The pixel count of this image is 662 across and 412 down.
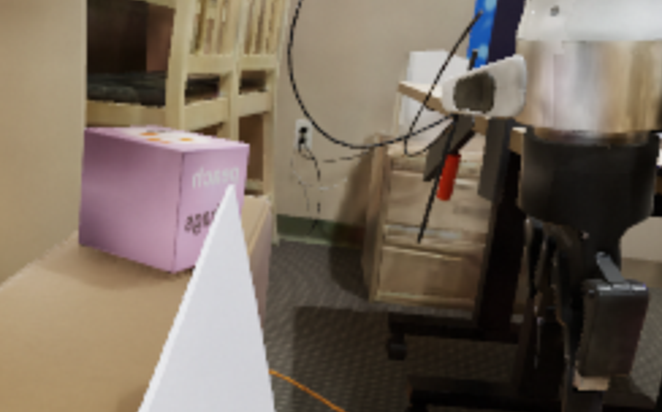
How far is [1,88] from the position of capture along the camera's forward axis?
164.7 cm

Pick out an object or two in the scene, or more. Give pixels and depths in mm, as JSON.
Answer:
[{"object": "bar chair", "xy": [242, 104], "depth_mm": 2300}]

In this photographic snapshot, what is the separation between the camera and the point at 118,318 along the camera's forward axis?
259mm

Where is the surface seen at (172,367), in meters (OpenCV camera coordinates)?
(-0.030, 0.031, 0.127)

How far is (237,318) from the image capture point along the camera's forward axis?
0.653 ft

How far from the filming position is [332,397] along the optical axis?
1.597m

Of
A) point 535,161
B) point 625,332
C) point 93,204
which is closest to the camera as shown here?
point 93,204

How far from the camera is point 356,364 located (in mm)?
1776

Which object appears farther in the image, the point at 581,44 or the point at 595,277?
the point at 595,277

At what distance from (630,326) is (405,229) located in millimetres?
1821

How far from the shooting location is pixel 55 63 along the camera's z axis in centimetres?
161.5

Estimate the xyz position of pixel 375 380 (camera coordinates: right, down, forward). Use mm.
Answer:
(112, 445, 1698)

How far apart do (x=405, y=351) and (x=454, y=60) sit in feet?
3.216

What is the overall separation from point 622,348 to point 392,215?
70.39 inches

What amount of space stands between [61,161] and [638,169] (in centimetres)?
154.6

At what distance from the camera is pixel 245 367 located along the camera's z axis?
0.203 metres

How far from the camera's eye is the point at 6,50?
162.6 cm

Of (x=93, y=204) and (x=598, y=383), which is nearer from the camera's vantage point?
(x=93, y=204)
